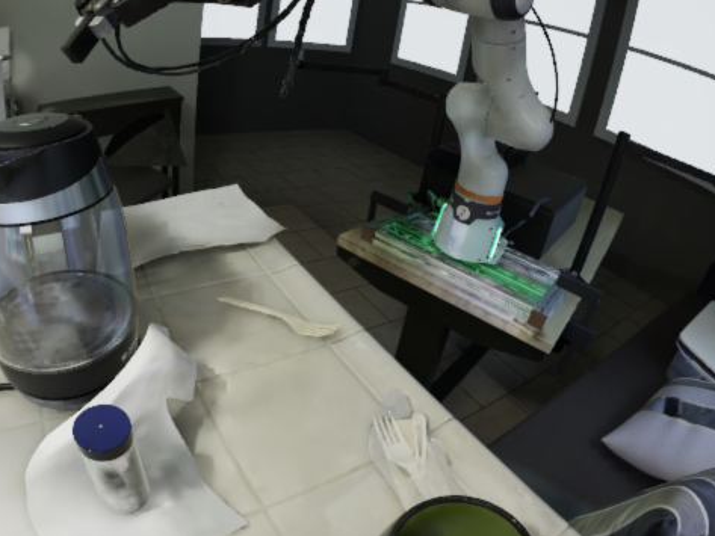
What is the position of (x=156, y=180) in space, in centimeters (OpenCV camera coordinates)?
(-93.7, -40.4, 203.4)

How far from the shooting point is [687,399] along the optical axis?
982 millimetres

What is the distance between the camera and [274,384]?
0.448m

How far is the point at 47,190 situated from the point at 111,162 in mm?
1757

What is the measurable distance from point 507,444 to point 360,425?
2.530ft

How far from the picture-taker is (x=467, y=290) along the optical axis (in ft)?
3.471

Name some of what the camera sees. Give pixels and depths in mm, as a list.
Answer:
- plastic fork (295, 322): 528 mm
- striped pillow (682, 437): 892 mm
- glass electric kettle (34, 283): 284 mm
- clear plastic packet (401, 465): 371 mm

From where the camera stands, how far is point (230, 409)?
40.9 centimetres

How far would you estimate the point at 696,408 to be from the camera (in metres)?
0.938

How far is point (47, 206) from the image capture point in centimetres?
27.7

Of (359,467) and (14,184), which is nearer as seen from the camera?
(14,184)

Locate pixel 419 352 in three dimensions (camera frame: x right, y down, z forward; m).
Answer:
(0.157, 0.215, 1.175)

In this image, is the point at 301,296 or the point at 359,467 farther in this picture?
the point at 301,296

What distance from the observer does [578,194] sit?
1380 millimetres

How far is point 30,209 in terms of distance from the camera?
0.883ft

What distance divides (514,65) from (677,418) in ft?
3.005

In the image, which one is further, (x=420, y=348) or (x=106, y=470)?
(x=420, y=348)

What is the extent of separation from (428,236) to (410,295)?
0.550ft
